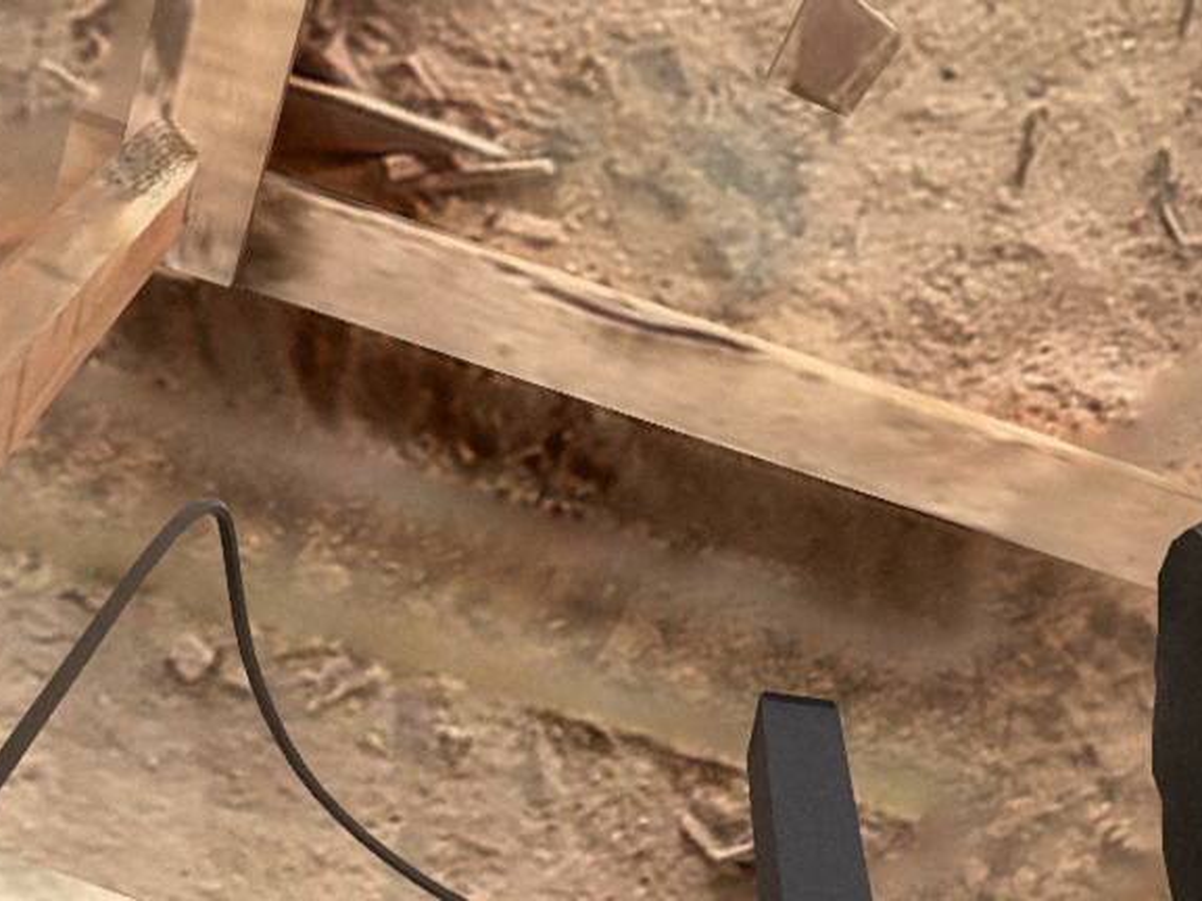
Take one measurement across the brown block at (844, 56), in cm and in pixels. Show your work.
Physical span: about 4.6 cm
Edge pixels: (788, 28), (880, 74)
Span in the image = sqrt((880 - 788)^2 + (74 - 28)^2) = 103 px
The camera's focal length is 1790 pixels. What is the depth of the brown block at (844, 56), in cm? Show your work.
Depth = focal length * physical span / span in the image = 1790 * 4.6 / 103 = 79.9 cm
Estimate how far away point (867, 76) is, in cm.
80.9
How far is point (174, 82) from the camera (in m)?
0.78
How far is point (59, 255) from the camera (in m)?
0.62
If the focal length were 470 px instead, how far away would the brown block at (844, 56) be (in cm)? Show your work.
Depth = focal length * physical span / span in the image = 470 * 4.6 / 103 = 21.0 cm
